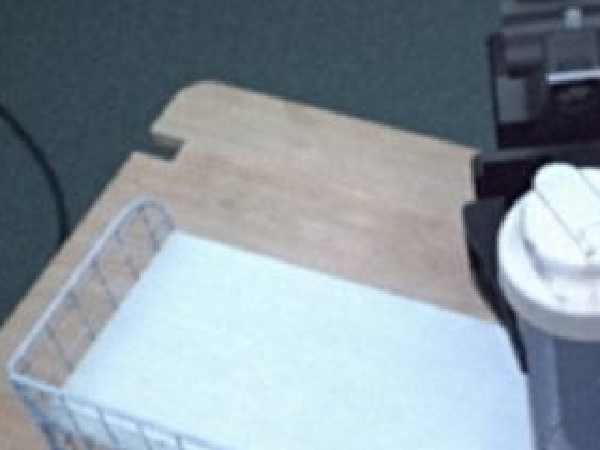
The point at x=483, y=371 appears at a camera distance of 83.4 cm.
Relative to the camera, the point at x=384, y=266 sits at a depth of 116.8 cm.
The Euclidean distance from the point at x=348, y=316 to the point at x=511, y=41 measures 21.1 cm.
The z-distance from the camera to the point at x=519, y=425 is 80.6 cm.
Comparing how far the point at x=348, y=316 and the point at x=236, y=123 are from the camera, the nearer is the point at x=348, y=316.
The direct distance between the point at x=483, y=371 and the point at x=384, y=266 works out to 33.9 cm.
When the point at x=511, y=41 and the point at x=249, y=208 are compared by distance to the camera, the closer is the point at x=511, y=41.
